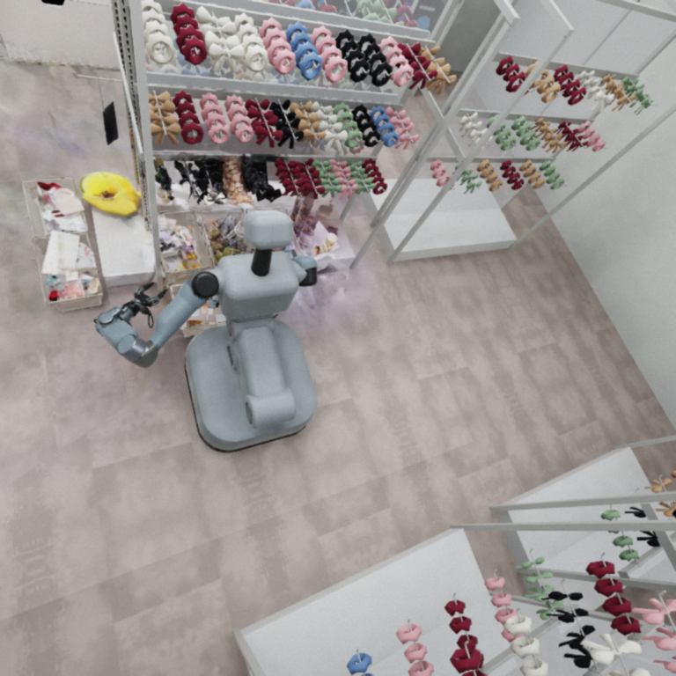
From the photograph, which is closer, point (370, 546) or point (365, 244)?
point (370, 546)

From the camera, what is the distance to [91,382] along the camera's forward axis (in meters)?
1.966

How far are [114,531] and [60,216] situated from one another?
1.568 meters

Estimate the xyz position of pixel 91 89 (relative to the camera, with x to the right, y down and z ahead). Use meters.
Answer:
(-1.603, -1.620, 2.665)

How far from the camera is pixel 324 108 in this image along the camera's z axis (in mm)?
1819

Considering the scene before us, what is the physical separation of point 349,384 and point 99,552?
1419 mm

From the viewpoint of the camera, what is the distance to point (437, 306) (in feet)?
9.484

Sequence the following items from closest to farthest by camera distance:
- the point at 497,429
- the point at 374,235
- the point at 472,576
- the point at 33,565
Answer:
the point at 33,565, the point at 472,576, the point at 374,235, the point at 497,429

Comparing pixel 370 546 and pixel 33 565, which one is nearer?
pixel 33 565

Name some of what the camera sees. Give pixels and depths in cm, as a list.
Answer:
- open container (63, 306): 199.4 cm
- black bows (191, 171): 182.1 cm
- yellow plush toy (114, 190): 221.8 cm

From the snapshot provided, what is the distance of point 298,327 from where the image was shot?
8.060 feet

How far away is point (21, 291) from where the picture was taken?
2.027 m

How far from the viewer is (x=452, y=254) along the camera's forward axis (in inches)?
124.29

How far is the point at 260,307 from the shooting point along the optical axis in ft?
5.479

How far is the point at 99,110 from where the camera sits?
8.583ft

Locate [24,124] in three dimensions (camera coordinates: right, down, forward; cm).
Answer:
(-184.3, -125.4, 240.2)

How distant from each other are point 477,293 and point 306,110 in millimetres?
1869

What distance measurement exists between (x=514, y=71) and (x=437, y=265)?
4.435 ft
